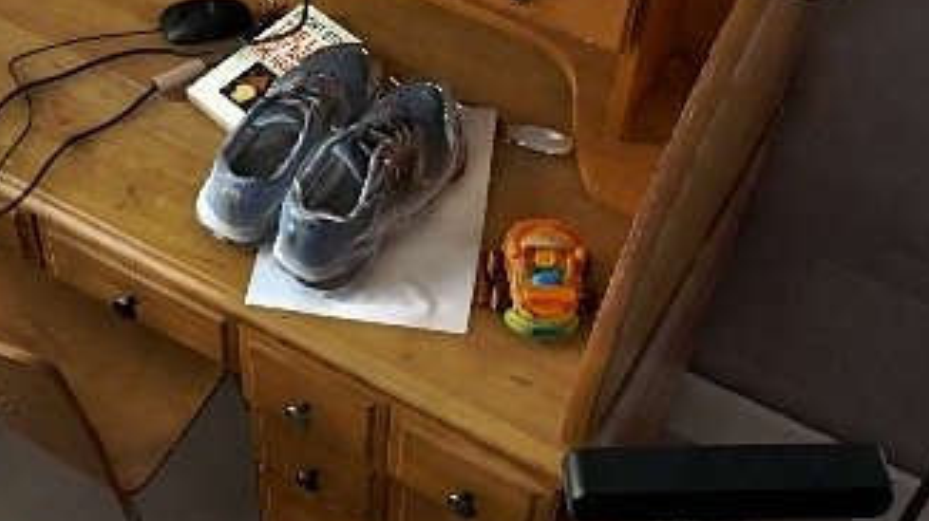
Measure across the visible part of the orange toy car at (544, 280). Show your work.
Actual size ≈ 11.6 cm
Opposite edges: (544, 219), (544, 338)
Apparent size = 338 - 219 = 119 px
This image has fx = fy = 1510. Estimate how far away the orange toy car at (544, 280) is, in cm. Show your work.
Depth = focal length · actual size / apparent size = 1510 · 11.6 / 119 = 147.2 cm
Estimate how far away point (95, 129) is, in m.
1.580
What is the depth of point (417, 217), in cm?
151.0
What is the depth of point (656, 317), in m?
1.425
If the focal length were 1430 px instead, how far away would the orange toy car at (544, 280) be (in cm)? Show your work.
Depth = focal length · actual size / apparent size = 1430 · 11.6 / 119 = 139.4 cm
